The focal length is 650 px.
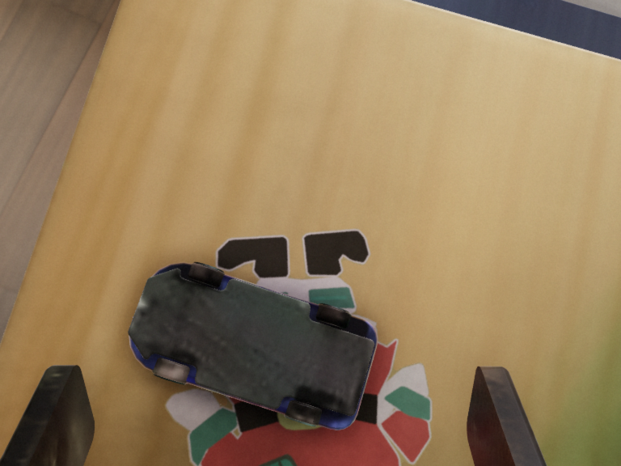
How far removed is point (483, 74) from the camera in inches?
8.92

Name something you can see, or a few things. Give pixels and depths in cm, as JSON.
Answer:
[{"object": "toy car", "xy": [279, 366], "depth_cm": 17.9}]

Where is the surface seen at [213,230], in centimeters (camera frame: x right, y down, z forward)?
(-3.1, -0.1, 20.7)

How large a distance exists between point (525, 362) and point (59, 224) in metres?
0.154

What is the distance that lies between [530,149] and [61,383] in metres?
0.166

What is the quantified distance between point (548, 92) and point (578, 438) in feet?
0.382

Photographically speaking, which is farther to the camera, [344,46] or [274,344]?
[344,46]

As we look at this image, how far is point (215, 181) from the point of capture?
0.211m

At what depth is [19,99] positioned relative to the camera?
1.190m

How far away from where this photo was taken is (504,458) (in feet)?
0.396

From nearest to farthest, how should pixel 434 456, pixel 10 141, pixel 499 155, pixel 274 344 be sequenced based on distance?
pixel 274 344 → pixel 434 456 → pixel 499 155 → pixel 10 141

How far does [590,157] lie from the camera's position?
0.224 meters

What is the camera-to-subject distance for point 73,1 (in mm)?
1237

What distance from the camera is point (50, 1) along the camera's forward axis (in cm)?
123.3

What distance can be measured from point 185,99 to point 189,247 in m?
0.050

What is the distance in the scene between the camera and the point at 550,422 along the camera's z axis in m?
0.205

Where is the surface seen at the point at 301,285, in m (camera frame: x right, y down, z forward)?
(-0.003, 0.017, 0.206)

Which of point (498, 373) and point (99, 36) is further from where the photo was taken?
point (99, 36)
